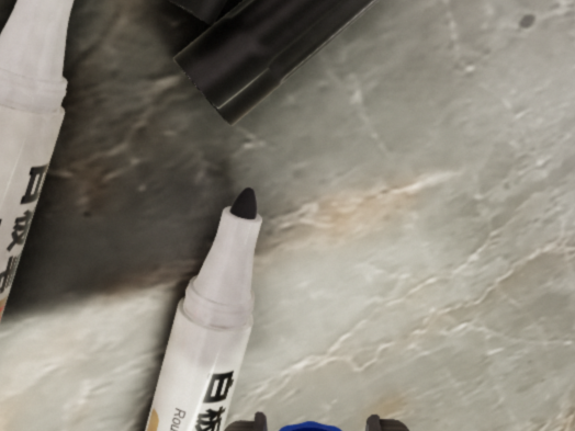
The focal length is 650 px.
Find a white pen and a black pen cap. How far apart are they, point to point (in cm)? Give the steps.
White pen: pixel (221, 308), depth ≈ 10.9 cm
Black pen cap: pixel (261, 46), depth ≈ 9.7 cm
Offset across the image ≈ 4.3 cm
Depth offset = 10.9 - 9.7 = 1.2 cm
Distance = √(offset across the image² + depth offset²) = √(4.3² + 1.2²) = 4.5 cm
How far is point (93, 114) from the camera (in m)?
0.10
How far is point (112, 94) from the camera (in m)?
0.10
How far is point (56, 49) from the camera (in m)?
0.09
